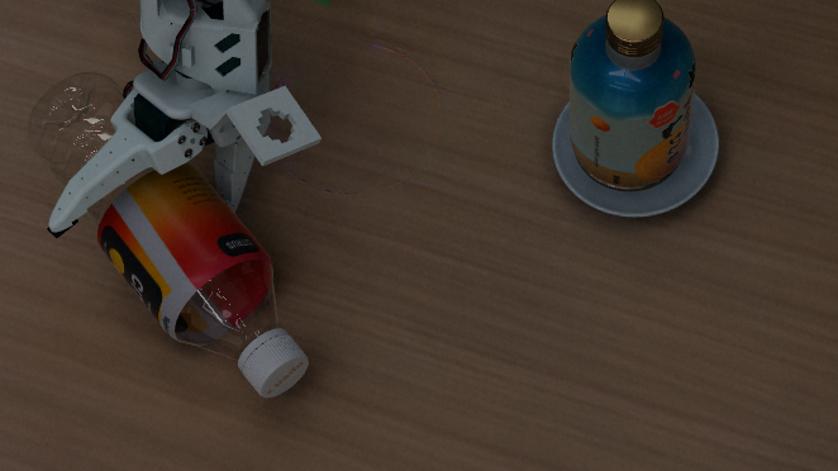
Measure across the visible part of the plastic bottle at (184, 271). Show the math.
Physical size ~ 6.6 cm
Endpoints: (143, 303), (244, 225)
Size in the image = sqrt((244 - 143)**2 + (303 - 225)**2) = 128 px
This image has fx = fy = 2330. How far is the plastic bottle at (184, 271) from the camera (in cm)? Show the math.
Distance from the camera = focal length * physical size / size in the image = 2330 * 6.6 / 128 = 120.1 cm
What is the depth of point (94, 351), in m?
1.255
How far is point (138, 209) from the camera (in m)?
1.215
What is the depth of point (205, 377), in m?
1.241
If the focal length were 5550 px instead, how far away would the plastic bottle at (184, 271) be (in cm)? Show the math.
Distance from the camera = focal length * physical size / size in the image = 5550 * 6.6 / 128 = 286.2 cm
